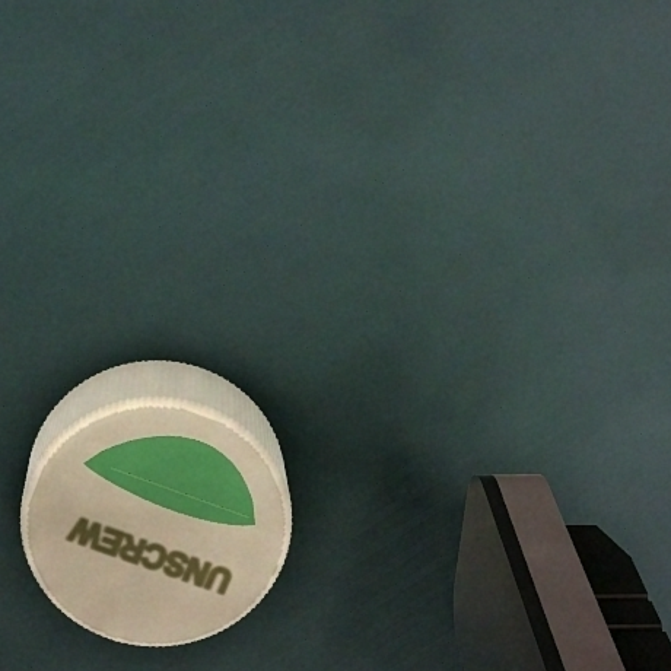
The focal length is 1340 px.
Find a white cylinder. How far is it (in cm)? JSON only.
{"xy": [146, 455], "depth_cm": 15.0}
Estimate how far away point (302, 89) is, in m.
0.15
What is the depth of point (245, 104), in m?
0.15
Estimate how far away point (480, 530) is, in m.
0.14
